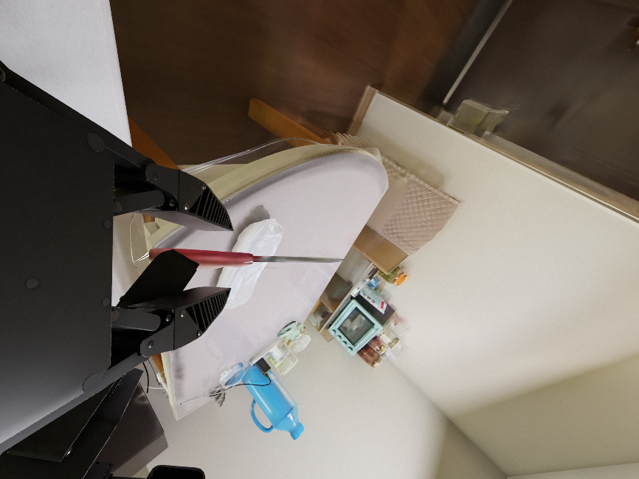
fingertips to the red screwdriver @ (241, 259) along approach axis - 1.6cm
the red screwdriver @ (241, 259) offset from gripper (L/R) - right 1.2cm
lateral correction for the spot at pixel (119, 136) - left
